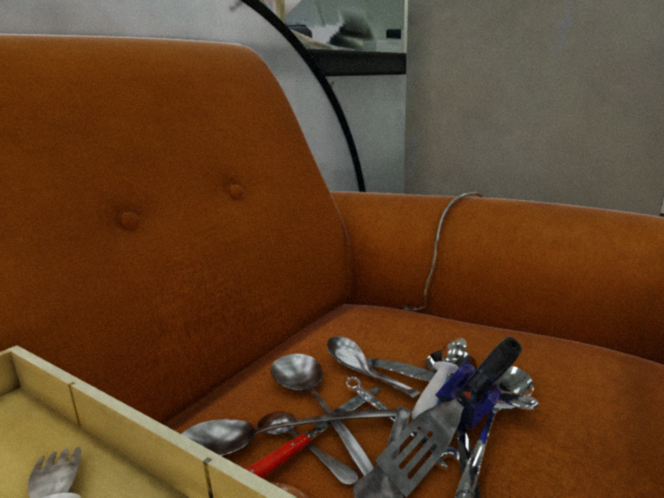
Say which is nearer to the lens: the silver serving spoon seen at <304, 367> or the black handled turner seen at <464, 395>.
the black handled turner
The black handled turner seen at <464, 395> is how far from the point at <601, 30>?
approx. 0.637 metres
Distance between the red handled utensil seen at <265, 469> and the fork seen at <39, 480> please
approx. 0.203 metres
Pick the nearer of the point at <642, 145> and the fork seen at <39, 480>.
the fork seen at <39, 480>
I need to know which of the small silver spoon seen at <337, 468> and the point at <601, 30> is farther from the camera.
the point at <601, 30>
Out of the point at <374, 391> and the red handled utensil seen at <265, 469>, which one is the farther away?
the point at <374, 391>
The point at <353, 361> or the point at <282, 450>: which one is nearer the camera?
the point at <282, 450>
